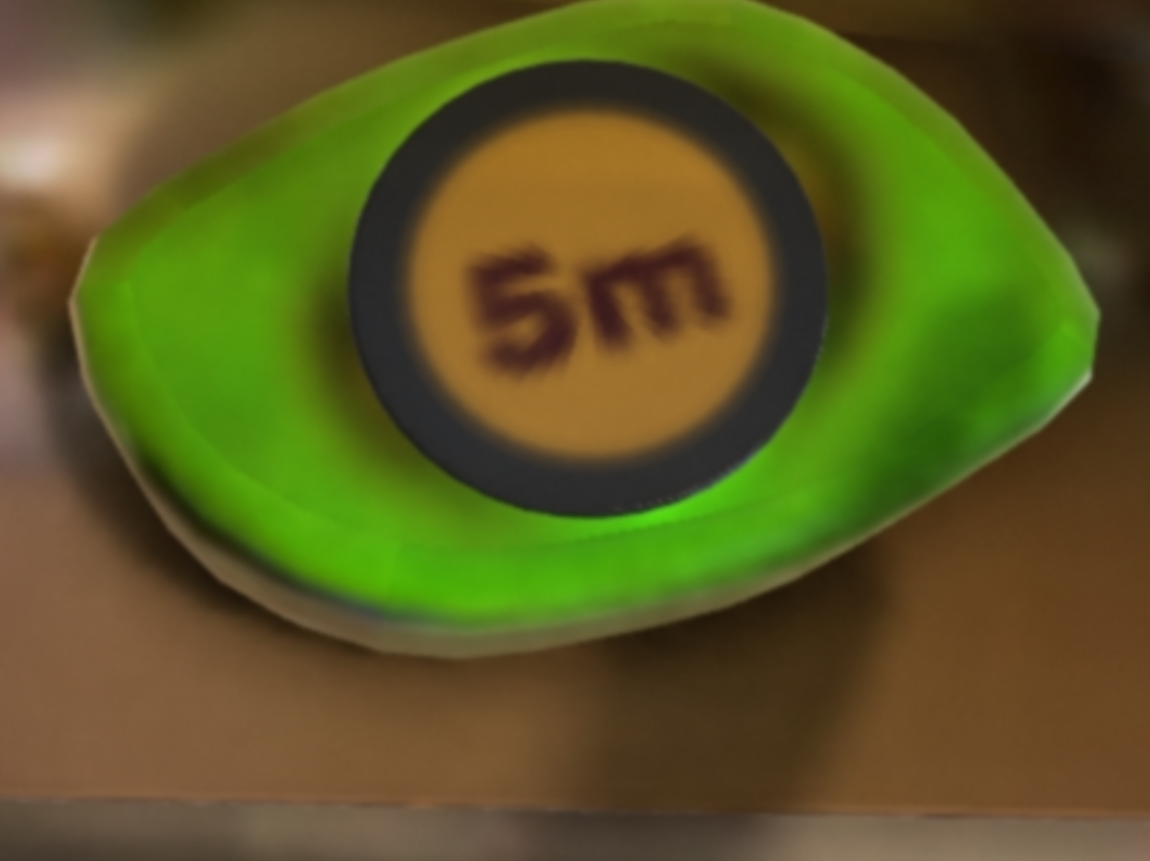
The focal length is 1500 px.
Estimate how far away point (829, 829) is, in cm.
13.7
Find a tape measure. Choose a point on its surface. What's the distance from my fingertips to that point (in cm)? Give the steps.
Where the fingertips would meet: at (566, 350), depth ≈ 8.7 cm
Tape measure: at (537, 287), depth ≈ 10.8 cm
Forward = object depth − fingertip depth = 10.8 − 8.7 = 2.1 cm
Right of the fingertips ≈ -0.2 cm
Down from the fingertips ≈ -0.8 cm
Straight-line distance = √(forward² + right² + down²) = √(2.1² + (-0.2)² + (-0.8)²) = 2.3 cm
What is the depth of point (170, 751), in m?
0.128
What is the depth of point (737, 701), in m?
0.134
